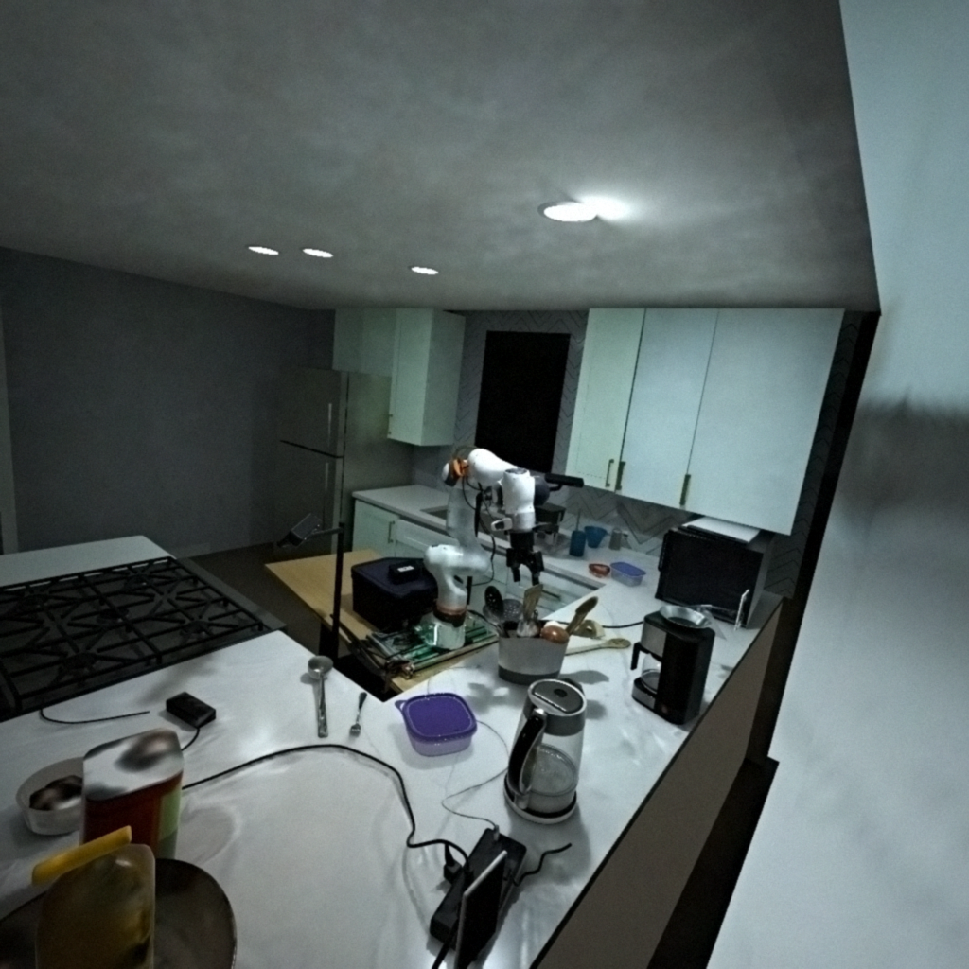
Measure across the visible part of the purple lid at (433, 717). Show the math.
Real size ~ 16.8 cm
Edge pixels: (405, 722), (472, 711)
Apparent size = sqrt((472 - 405)**2 + (722 - 711)**2) = 68 px
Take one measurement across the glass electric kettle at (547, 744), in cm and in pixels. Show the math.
Real size ~ 14.1 cm
Edge pixels: (513, 740), (582, 748)
Apparent size = sqrt((582 - 513)**2 + (748 - 740)**2) = 69 px
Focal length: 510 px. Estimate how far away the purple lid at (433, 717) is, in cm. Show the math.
Distance from the camera = focal length * real size / apparent size = 510 * 16.8 / 68 = 126.0 cm
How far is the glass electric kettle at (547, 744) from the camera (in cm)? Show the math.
Distance from the camera = focal length * real size / apparent size = 510 * 14.1 / 69 = 104.2 cm
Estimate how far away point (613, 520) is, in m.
3.011
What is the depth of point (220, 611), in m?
1.714
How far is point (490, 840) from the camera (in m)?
0.934
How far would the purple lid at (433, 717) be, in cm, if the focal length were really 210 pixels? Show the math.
Distance from the camera = focal length * real size / apparent size = 210 * 16.8 / 68 = 51.9 cm
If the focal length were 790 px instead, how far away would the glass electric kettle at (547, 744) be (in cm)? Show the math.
Distance from the camera = focal length * real size / apparent size = 790 * 14.1 / 69 = 161.4 cm
